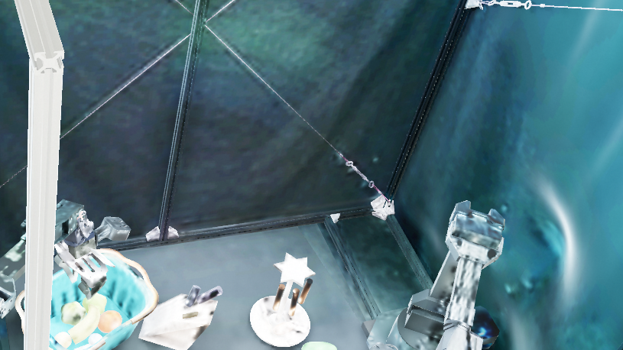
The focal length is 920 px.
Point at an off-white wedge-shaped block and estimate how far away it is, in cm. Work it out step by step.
Position in the image: (165, 328)
Opposite edges: (169, 347), (185, 294)
Size in pixels = sqrt((185 - 169)**2 + (347 - 294)**2) = 55 px
Real size ~ 11.9 cm
Distance = focal length * real size / size in pixels = 920 * 11.9 / 55 = 199.1 cm
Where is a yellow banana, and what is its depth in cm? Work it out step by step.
Position in the image: (90, 324)
Opposite edges: (73, 341), (98, 308)
Size in pixels = sqrt((98 - 73)**2 + (341 - 308)**2) = 41 px
Real size ~ 8.6 cm
Distance = focal length * real size / size in pixels = 920 * 8.6 / 41 = 193.0 cm
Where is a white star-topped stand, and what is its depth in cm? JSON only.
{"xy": [287, 270], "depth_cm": 195.3}
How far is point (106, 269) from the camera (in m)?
1.75
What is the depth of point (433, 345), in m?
1.97
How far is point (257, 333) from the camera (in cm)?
203.2
